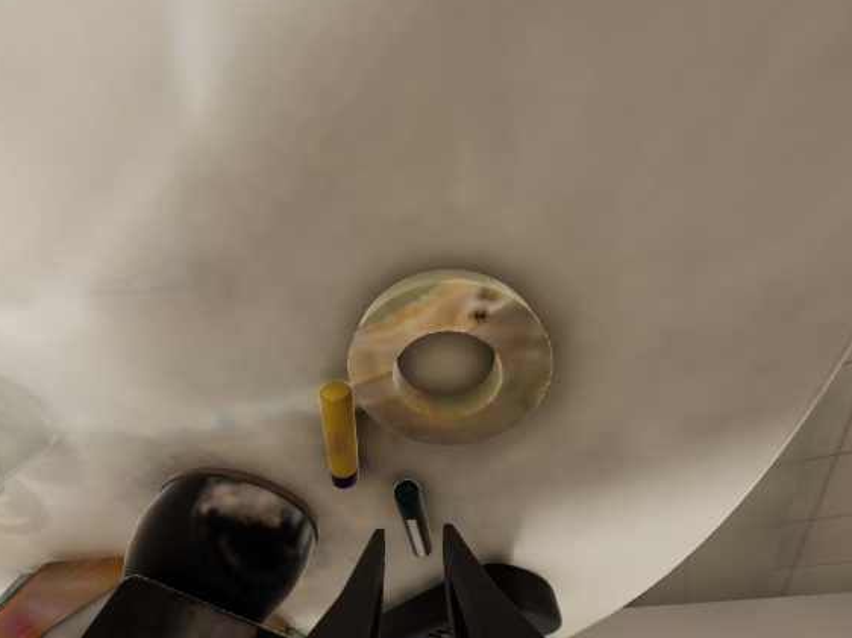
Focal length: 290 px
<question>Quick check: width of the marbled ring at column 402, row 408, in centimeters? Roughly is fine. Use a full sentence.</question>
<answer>Side to side, the width of the marbled ring at column 402, row 408 is about 5 cm.</answer>
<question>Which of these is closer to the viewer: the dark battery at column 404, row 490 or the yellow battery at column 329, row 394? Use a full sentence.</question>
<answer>Of the dark battery at column 404, row 490 and the yellow battery at column 329, row 394, the one in front from the camera's view is the yellow battery.</answer>
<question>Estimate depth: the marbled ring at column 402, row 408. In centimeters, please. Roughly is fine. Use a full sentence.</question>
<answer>Seen from the camera, the marbled ring at column 402, row 408 lies at a depth of 8 cm.</answer>
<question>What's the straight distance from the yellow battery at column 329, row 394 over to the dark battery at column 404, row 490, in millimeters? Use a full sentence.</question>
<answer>The distance from the yellow battery at column 329, row 394 to the dark battery at column 404, row 490 is 50 mm.</answer>
